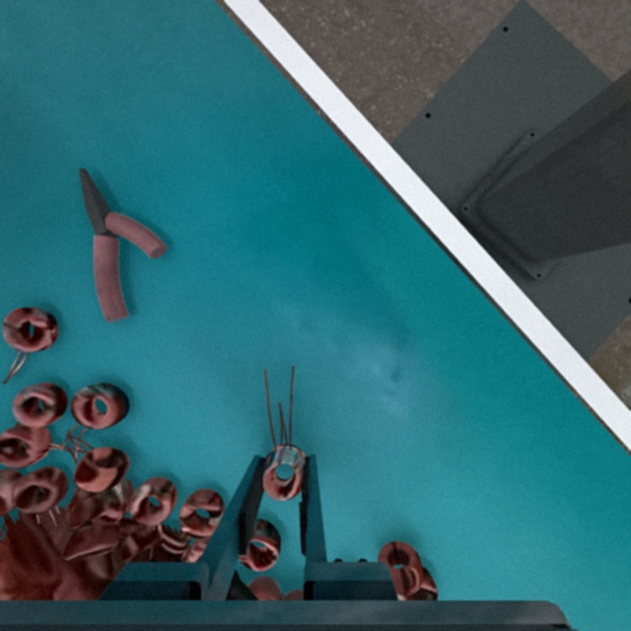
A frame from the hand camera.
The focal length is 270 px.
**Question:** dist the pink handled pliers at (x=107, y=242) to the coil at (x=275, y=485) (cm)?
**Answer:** Approximately 17.9 cm

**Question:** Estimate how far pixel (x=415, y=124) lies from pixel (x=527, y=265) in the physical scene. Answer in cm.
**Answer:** Approximately 31.2 cm

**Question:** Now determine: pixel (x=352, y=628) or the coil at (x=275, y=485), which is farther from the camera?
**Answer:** The coil at (x=275, y=485)

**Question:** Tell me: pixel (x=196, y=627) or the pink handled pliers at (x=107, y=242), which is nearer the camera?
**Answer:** Pixel (x=196, y=627)

